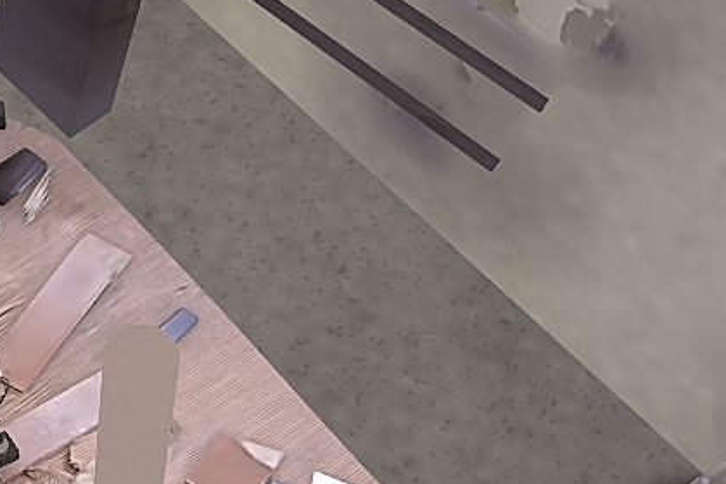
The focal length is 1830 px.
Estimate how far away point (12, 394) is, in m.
4.36
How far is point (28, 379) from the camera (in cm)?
436.4
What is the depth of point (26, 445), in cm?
429.0
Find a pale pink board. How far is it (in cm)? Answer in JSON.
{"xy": [92, 263], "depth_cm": 455.1}
